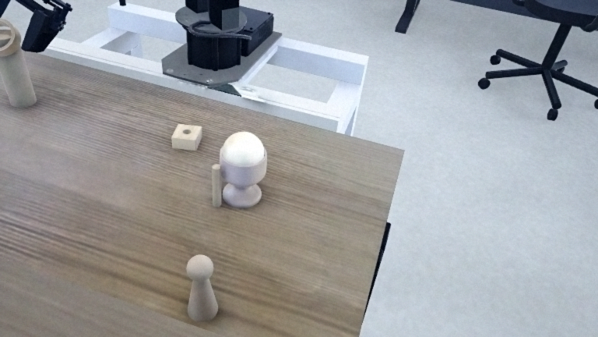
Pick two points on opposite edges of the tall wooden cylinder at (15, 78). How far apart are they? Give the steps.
Actual size ≈ 7.0 cm
Edge pixels: (9, 55), (24, 107)
Apparent size = √((24 - 9)² + (107 - 55)²) = 54 px
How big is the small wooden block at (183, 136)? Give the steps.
Actual size ≈ 3.6 cm
Edge pixels: (172, 135), (201, 138)
Apparent size = √((201 - 172)² + (138 - 135)²) = 29 px
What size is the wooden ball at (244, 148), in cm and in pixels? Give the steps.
Actual size ≈ 4.0 cm
Edge pixels: (222, 148), (263, 148)
Apparent size = 263 - 222 = 41 px
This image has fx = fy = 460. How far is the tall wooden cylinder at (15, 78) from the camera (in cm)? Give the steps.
Distance from the camera = focal length × actual size / apparent size = 460 × 7.0 / 54 = 59.6 cm
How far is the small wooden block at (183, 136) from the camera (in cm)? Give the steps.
Distance from the camera = focal length × actual size / apparent size = 460 × 3.6 / 29 = 57.1 cm
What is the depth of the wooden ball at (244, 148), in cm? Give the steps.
Distance from the camera = focal length × actual size / apparent size = 460 × 4.0 / 41 = 44.9 cm
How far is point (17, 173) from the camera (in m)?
0.485
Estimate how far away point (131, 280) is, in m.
0.395
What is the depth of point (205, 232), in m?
0.447
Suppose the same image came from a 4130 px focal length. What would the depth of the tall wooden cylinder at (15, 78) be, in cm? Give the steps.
Distance from the camera = focal length × actual size / apparent size = 4130 × 7.0 / 54 = 535.4 cm
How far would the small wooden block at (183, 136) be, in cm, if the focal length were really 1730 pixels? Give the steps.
Distance from the camera = focal length × actual size / apparent size = 1730 × 3.6 / 29 = 214.8 cm
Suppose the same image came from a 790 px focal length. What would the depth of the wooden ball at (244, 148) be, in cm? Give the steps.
Distance from the camera = focal length × actual size / apparent size = 790 × 4.0 / 41 = 77.1 cm
